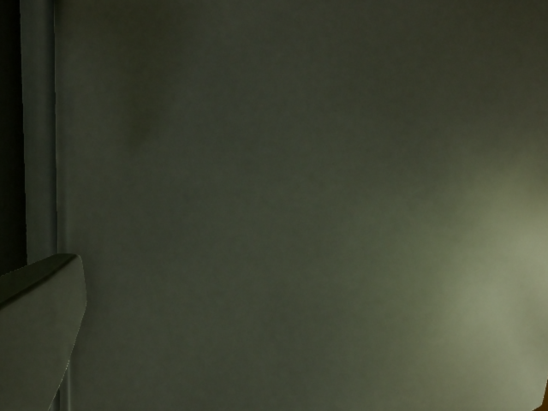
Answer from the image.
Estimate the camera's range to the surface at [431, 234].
about 19.9 centimetres
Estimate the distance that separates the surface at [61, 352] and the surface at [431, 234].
about 13.4 centimetres
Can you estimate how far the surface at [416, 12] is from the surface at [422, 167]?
about 4.6 centimetres
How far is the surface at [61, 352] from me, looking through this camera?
about 9.6 centimetres
